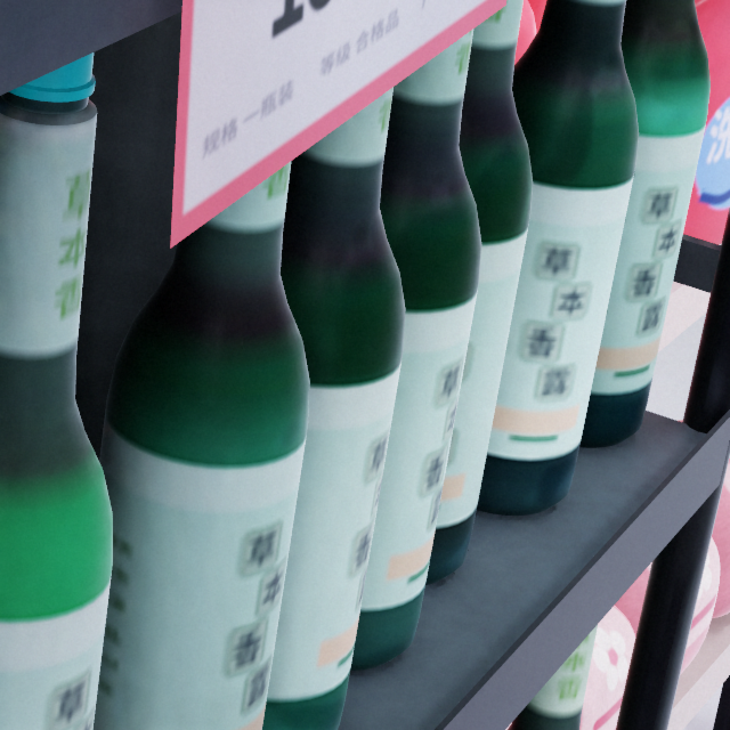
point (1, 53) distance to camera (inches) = 16
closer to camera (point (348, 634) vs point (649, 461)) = point (348, 634)
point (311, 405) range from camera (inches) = 27
